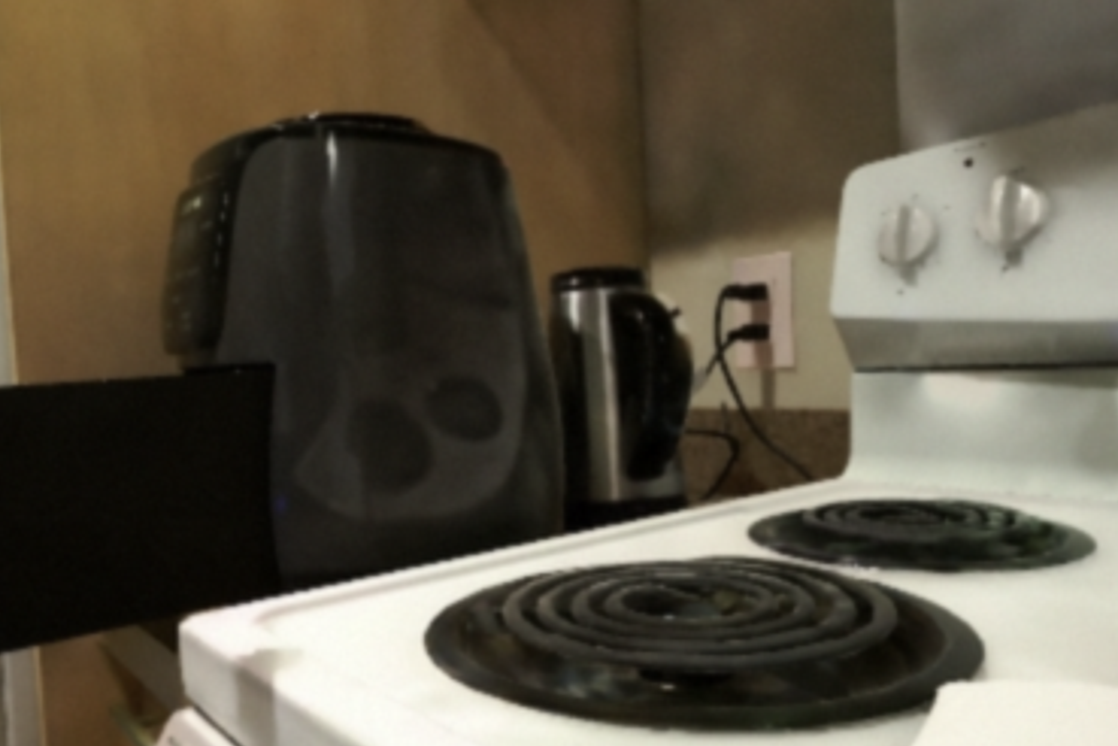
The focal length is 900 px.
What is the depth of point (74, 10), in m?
0.71
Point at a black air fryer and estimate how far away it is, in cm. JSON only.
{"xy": [419, 316], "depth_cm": 57.6}
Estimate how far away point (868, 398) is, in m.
0.75
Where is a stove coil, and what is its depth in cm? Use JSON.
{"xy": [652, 644], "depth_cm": 34.7}
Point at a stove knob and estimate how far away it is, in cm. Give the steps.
Pixel: (1007, 228)
Edge pixels: (984, 200), (1038, 234)
Size in pixels = sqrt((1038 - 984)**2 + (234 - 200)**2) = 64 px
Physical size ~ 4.4 cm
Depth = focal length * physical size / size in pixels = 900 * 4.4 / 64 = 61.9 cm
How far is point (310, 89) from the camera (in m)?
0.82
